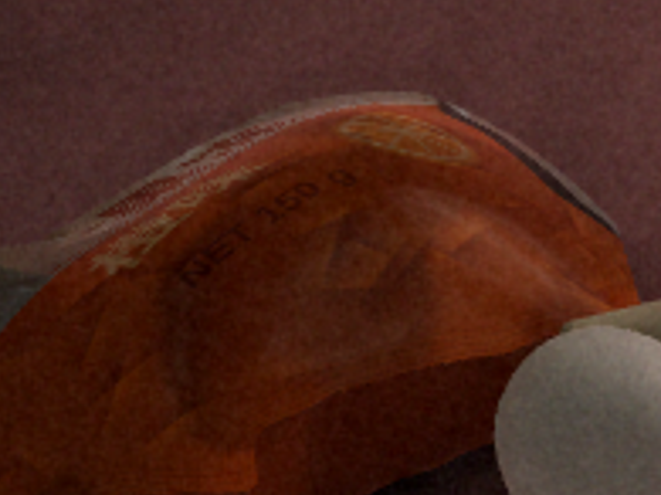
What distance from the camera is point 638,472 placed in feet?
1.599

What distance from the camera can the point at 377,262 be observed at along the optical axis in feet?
1.675

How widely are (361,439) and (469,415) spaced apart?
1.4 cm

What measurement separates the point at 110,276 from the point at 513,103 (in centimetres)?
9.2

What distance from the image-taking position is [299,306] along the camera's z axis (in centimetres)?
50.6

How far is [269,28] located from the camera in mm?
621

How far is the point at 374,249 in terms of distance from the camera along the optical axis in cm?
51.1

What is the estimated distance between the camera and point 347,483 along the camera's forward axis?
51.7cm

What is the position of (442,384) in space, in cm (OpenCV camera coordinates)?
(1.3, 1.6, 51.2)

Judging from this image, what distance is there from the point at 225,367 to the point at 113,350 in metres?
0.015

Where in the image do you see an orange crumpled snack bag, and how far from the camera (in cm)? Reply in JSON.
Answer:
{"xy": [177, 327], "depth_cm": 50.5}

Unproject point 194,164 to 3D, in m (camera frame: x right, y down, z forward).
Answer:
(-0.017, -0.010, 0.555)

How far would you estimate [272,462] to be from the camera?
50.3 centimetres

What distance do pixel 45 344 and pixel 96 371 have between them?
0.011 meters

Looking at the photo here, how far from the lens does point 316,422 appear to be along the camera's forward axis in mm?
506
